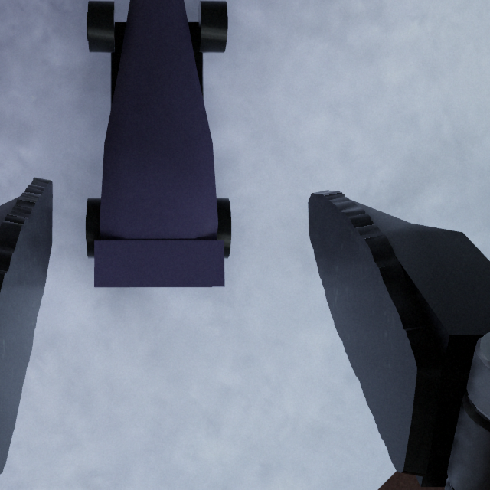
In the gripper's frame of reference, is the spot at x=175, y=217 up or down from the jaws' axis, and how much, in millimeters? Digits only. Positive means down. 13
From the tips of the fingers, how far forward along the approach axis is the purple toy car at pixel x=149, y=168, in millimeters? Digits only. 30
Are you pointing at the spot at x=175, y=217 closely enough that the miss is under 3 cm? Yes
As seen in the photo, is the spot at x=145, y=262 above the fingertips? No
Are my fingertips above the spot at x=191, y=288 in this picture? Yes
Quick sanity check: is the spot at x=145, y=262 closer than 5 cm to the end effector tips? Yes
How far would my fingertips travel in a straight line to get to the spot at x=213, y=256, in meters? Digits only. 0.029
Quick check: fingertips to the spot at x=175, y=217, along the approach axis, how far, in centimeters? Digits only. 2.4
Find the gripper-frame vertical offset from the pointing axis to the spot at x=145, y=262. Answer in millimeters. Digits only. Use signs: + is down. 21
